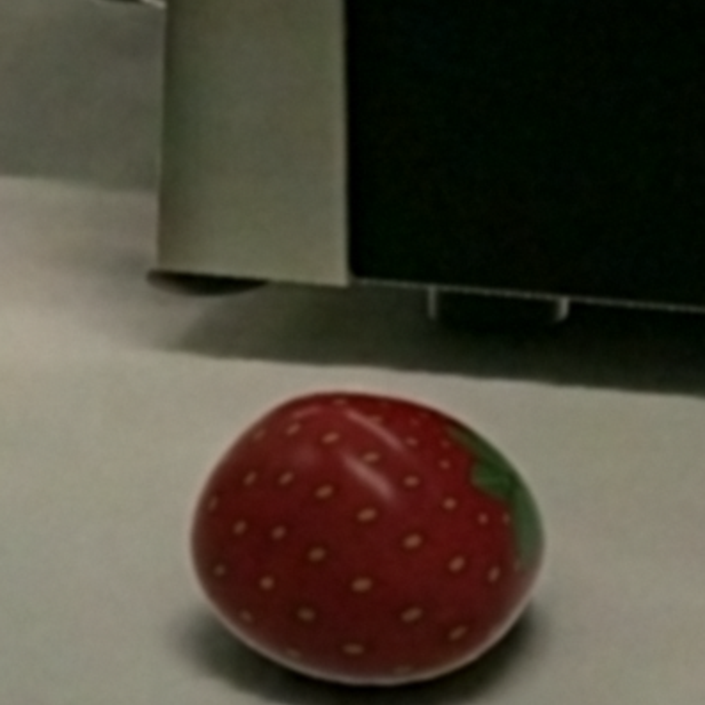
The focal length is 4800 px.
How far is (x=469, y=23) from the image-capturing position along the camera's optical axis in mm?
712

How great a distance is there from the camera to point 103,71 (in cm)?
89.8

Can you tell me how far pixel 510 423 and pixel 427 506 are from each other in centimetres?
10.8

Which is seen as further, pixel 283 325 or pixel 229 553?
pixel 283 325

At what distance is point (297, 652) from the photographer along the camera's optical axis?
0.613 meters

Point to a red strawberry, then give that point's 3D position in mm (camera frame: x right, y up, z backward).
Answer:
[370,565], at (2, -27, -604)

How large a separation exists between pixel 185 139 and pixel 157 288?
0.051 meters

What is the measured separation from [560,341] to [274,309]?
4.8cm

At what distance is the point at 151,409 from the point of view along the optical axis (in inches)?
28.45

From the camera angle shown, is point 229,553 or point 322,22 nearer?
point 229,553

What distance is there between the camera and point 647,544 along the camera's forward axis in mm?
668

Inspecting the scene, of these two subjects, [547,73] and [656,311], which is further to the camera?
[656,311]

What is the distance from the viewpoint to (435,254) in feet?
2.382

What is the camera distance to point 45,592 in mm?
654

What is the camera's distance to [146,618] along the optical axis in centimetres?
64.5

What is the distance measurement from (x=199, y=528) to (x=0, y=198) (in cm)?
21.1

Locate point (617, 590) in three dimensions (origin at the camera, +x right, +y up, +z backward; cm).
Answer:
(3.6, -3.2, -65.2)

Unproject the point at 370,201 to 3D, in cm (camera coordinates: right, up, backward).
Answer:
(0.3, 2.3, -72.7)
